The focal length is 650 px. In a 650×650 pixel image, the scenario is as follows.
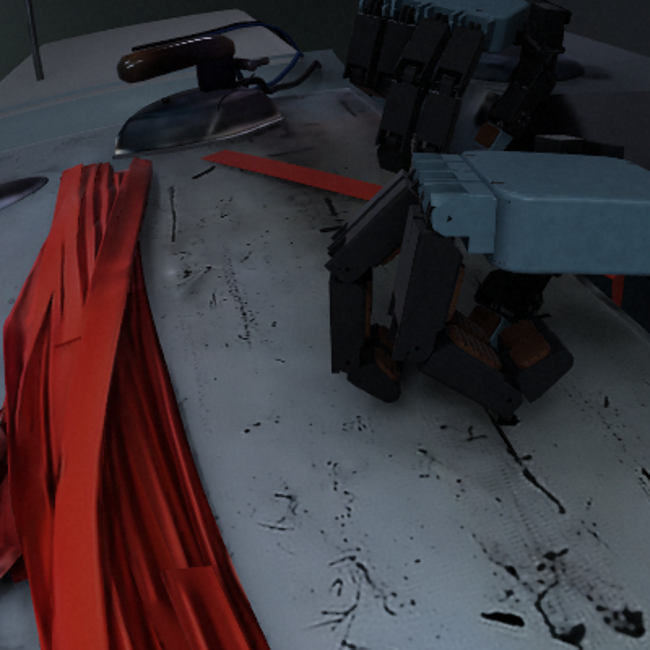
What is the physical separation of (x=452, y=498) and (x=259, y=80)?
0.674 meters

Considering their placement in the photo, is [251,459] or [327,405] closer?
[251,459]

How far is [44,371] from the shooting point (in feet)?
1.123

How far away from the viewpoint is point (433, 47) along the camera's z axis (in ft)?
1.316

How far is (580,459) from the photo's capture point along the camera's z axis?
0.925 ft

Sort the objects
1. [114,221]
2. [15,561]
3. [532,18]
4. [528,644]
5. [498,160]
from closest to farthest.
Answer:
1. [528,644]
2. [15,561]
3. [498,160]
4. [532,18]
5. [114,221]

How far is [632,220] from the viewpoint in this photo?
21.4cm

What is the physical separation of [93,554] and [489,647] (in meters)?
0.150

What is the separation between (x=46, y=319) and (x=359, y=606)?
270mm

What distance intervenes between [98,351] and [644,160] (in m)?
0.890

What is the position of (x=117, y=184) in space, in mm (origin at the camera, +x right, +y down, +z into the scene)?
(-197, -132, 585)

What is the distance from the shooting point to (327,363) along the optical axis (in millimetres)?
360

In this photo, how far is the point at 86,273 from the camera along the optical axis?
42.1 cm

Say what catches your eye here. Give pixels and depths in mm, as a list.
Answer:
- dark iron [231,112]: 704 mm

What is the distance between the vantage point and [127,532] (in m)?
0.245

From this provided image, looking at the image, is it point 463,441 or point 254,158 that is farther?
point 254,158

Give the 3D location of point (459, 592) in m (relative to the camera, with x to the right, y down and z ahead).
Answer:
(0.050, 0.103, 0.232)

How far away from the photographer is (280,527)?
0.877ft
